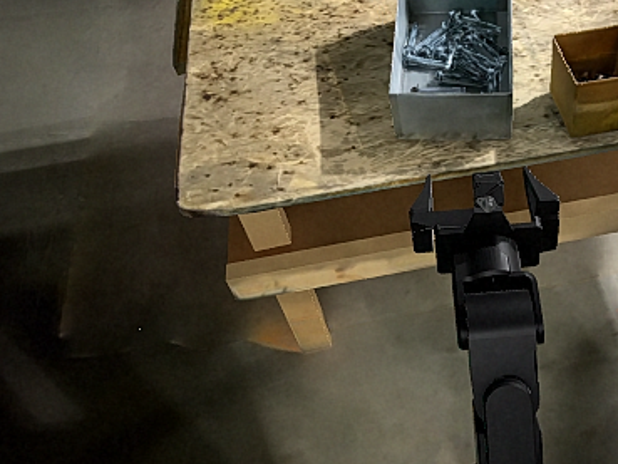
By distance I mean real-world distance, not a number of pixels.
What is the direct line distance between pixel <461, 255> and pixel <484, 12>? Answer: roughly 69.7 centimetres
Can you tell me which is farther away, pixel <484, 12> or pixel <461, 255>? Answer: pixel <484, 12>
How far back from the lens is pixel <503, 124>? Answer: roughly 99.4 centimetres
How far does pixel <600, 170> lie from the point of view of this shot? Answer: roughly 142.8 centimetres
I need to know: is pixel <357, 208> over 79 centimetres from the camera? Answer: yes
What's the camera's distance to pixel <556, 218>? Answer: roughly 66.5 centimetres
